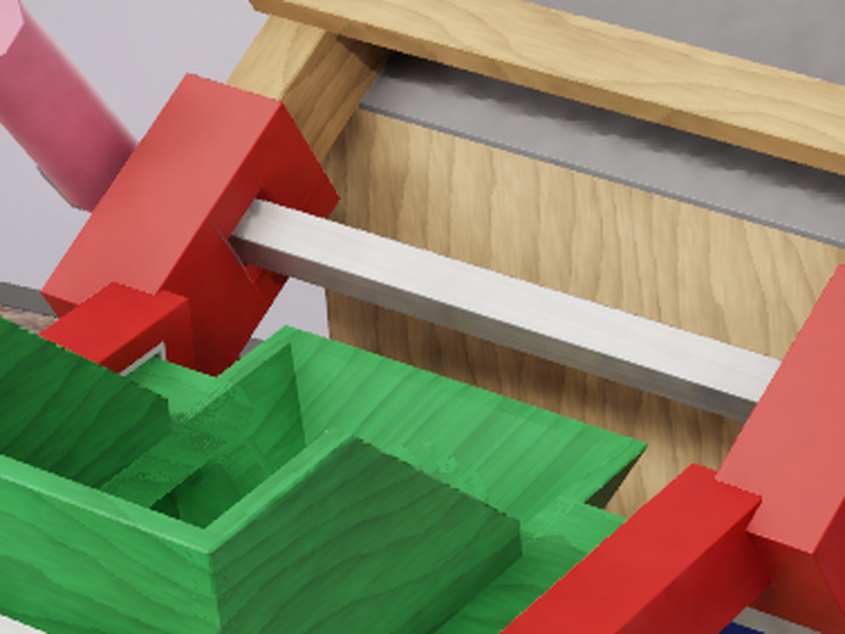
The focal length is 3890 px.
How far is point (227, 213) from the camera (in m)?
0.533
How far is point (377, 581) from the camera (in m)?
0.452
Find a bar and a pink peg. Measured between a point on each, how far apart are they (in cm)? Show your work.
Bar: pixel (474, 310), depth: about 51.6 cm
Pink peg: pixel (72, 155), depth: about 53.6 cm
Gap in the image plane: about 5.9 cm
Depth gap = 53.6 - 51.6 = 2.0 cm
Total distance = sqrt(gap in the image plane^2 + depth gap^2) = sqrt(5.9^2 + 2.0^2) = 6.2 cm
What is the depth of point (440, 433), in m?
0.511
